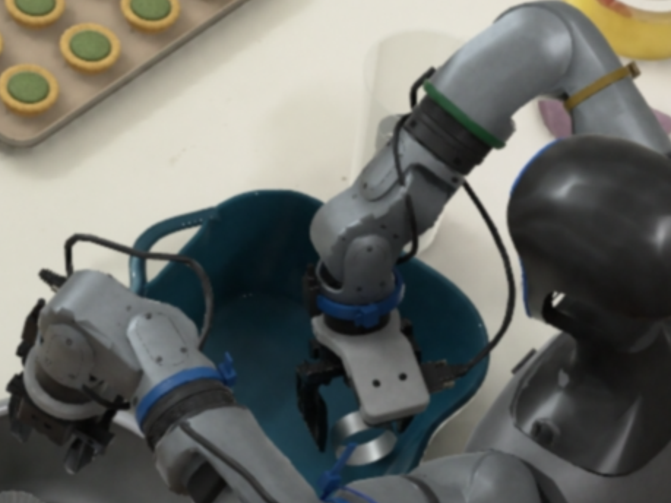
Estimate how far the green tart at (x=148, y=9) lies from the spot at pixel (x=622, y=370) in the physical scene. I need it in m.
around 0.71 metres
Is the spot at pixel (x=622, y=370) at less than 1.7 metres from the camera?
no
I need to know: is the green tart at (x=148, y=9) over 2 metres from the camera?
yes
How much distance separates the camera from the spot at pixel (x=418, y=285)? I need it in m.
around 2.53 metres
